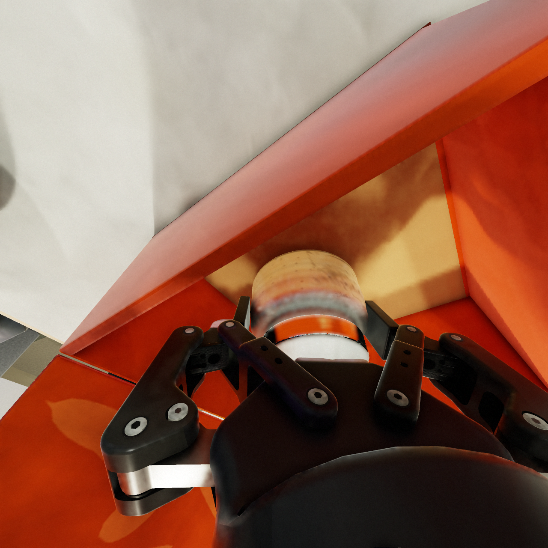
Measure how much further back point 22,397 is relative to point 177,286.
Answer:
0.8 in
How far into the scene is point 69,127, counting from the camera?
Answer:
5.1 in
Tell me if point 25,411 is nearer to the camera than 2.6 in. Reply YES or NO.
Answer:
NO
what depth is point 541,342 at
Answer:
4.9 in
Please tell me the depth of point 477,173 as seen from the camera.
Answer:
4.3 in
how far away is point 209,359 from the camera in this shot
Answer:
4.3 in
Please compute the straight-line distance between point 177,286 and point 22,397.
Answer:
3.5 in
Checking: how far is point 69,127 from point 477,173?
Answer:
8.7 in
